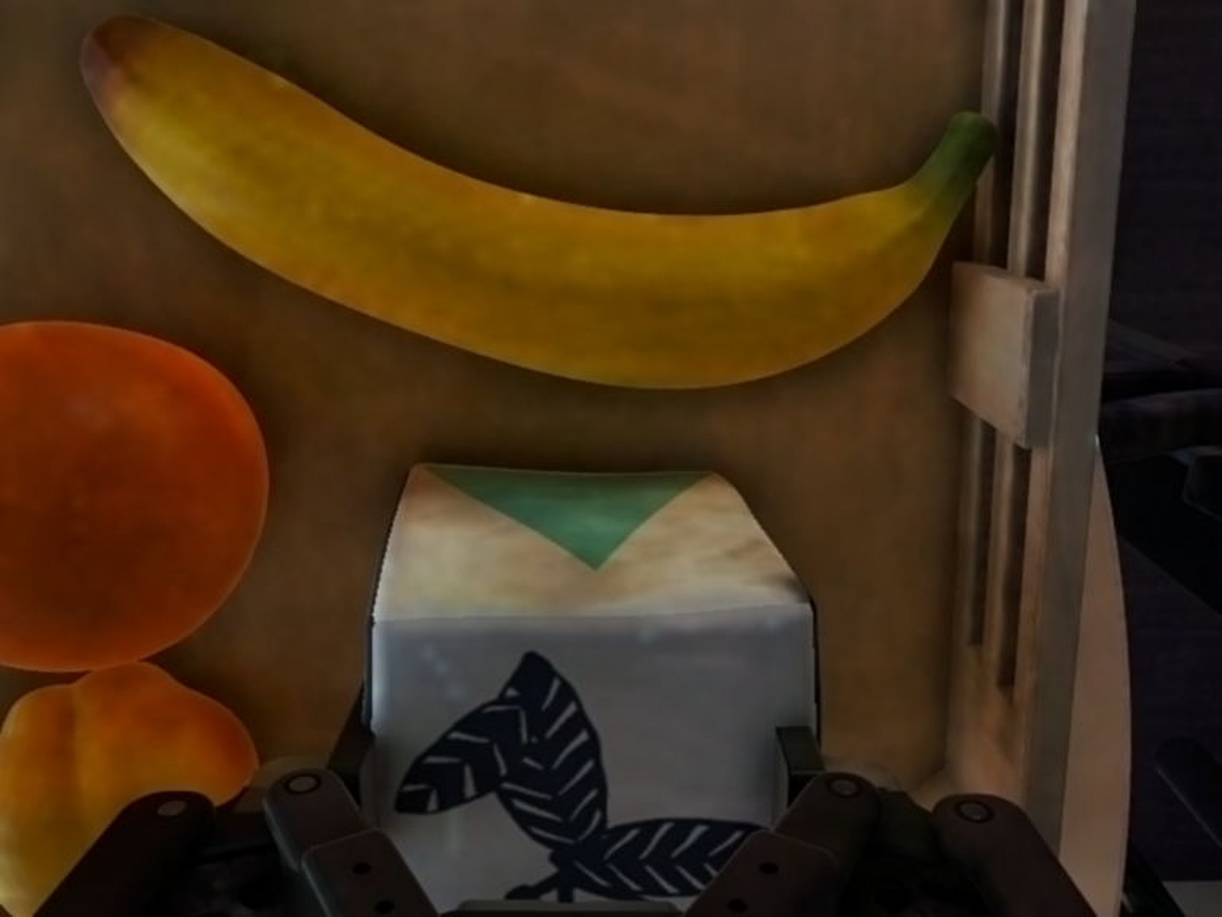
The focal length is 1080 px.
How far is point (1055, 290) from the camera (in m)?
0.199
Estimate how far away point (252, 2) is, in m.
0.231
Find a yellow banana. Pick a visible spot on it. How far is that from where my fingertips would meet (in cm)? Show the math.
Where the fingertips would meet: at (581, 690), depth ≈ 22.1 cm
Yellow banana: at (330, 187), depth ≈ 20.5 cm
Ahead = object depth − fingertip depth = 20.5 − 22.1 = -1.6 cm
Right of the fingertips ≈ -4.7 cm
Down from the fingertips ≈ -9.9 cm
Distance = √(ahead² + right² + down²) = √((-1.6)² + (-4.7)² + (-9.9)²) = 11.1 cm
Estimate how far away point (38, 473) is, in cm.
19.0
